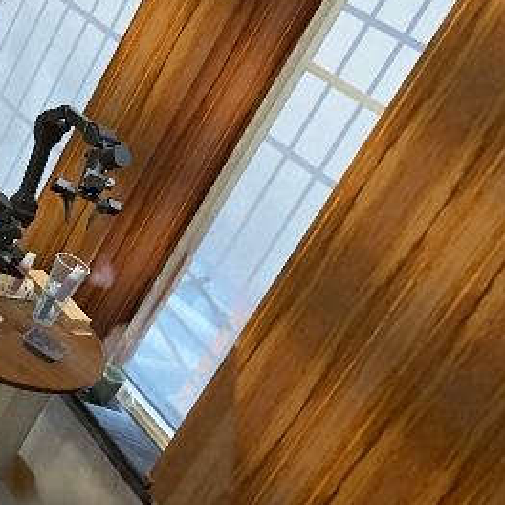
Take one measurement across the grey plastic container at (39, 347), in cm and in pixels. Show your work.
Real size ≈ 11.0 cm
Edge pixels: (25, 333), (62, 357)
Size in the image = √((62 - 25)² + (357 - 333)²) = 44 px
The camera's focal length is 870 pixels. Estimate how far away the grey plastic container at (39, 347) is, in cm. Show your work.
Depth = focal length · real size / size in the image = 870 · 11.0 / 44 = 217.5 cm
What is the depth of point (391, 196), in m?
2.058
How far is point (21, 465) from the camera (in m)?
2.830
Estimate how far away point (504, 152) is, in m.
1.891
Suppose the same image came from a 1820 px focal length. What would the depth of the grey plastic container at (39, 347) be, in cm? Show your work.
Depth = focal length · real size / size in the image = 1820 · 11.0 / 44 = 455.0 cm
